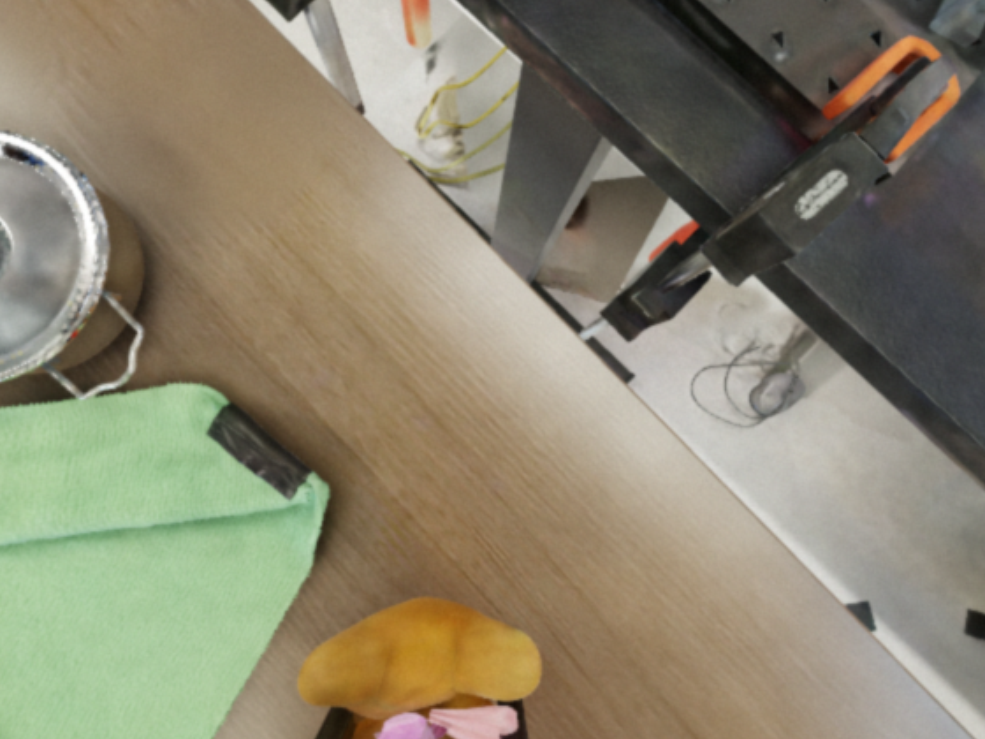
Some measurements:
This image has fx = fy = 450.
Up-down offset from the TCP line to the silver pot seen at column 111, row 312, per the wrist camera? Answer in centimetres. Round it. Don't use digits. Answer: up: thirteen centimetres
Would the hand remain short of the silver pot seen at column 111, row 312 following a 7 centimetres forward move along its axis? Answer: no
How far do I need to slide sideways to line up with the silver pot seen at column 111, row 312? Answer in centimetres. Round it. Don't use digits. Answer: left: fourteen centimetres
